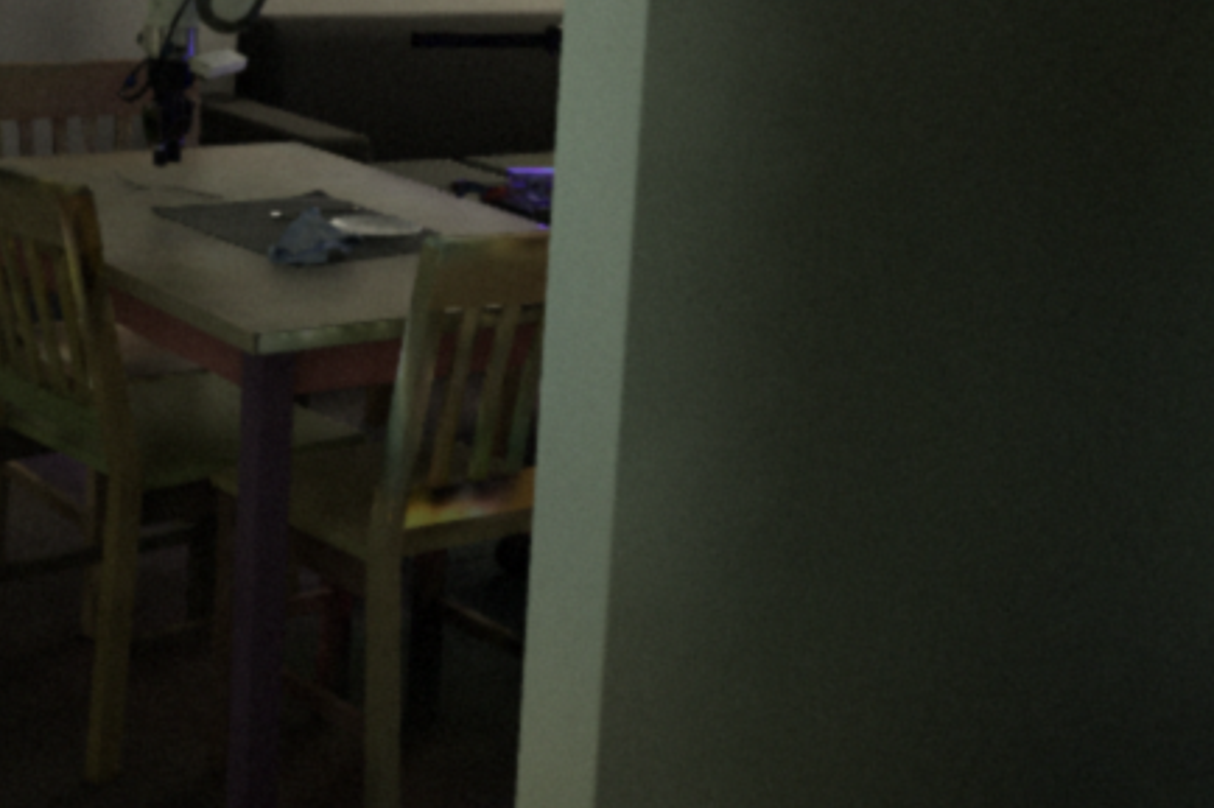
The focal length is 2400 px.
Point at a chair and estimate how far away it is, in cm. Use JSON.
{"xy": [362, 549], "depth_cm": 317.2}
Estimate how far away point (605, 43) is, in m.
2.115
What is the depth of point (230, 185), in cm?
396.6
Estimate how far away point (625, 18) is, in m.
2.090
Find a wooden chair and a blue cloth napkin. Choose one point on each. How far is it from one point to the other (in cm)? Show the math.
Wooden chair: at (191, 429), depth ≈ 364.9 cm
Blue cloth napkin: at (306, 230), depth ≈ 345.1 cm
Difference across the image ≈ 36.1 cm
Depth difference = 364.9 - 345.1 = 19.8 cm
Total distance = √(difference across the image² + depth difference²) = √(36.1² + 19.8²) = 41.2 cm
